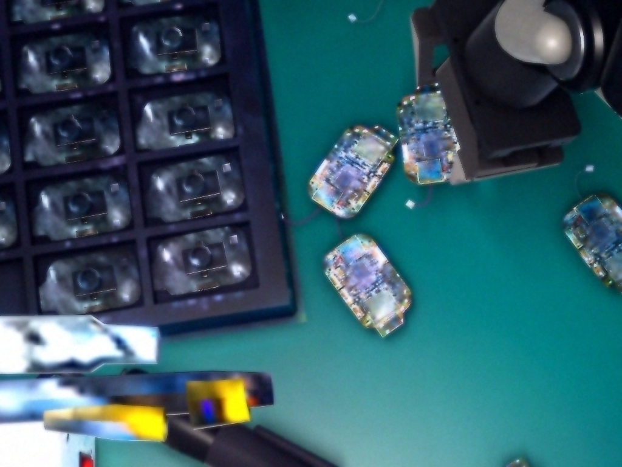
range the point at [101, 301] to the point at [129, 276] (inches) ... 1.0
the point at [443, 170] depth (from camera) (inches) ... 37.3
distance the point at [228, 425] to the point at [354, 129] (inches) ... 8.4
